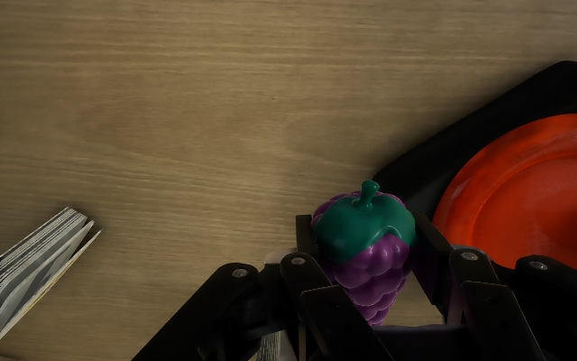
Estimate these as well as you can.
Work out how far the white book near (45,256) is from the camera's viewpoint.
About 265 millimetres.
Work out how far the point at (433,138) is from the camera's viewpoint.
About 277 millimetres.
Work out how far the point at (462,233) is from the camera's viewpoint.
About 228 millimetres.
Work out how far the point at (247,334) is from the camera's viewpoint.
About 116 millimetres.
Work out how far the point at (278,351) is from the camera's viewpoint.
About 253 millimetres.
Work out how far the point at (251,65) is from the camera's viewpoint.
About 272 millimetres.
